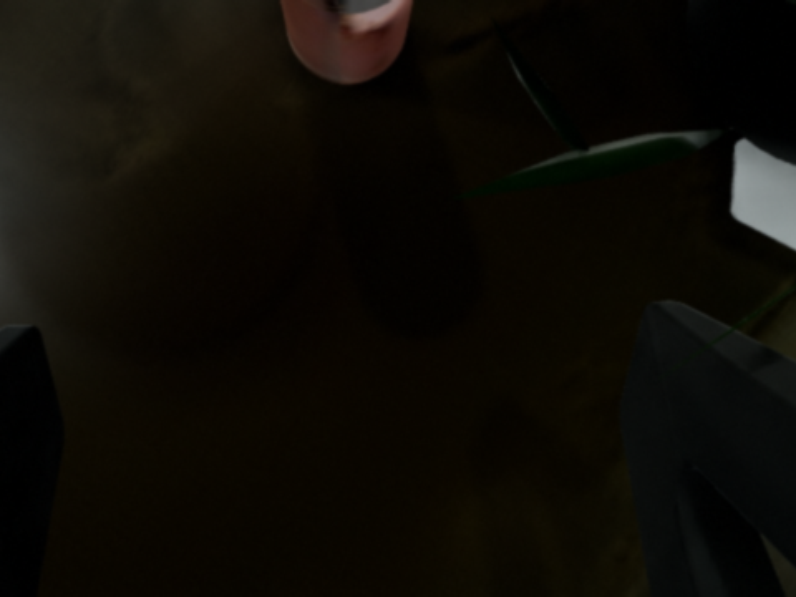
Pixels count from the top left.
**Where is the spot at pixel (29, 307) left-right relative to the gripper fingers, and how far? In mm, please.**
left: 65 millimeters

**Where is the spot at pixel (267, 563) left-right relative to the gripper fingers, and how far? In mm, please.**
left: 15 millimeters

**Where is the spot at pixel (153, 22) left-right relative to the gripper fingers, and how far? In mm, please.**
left: 40 millimeters

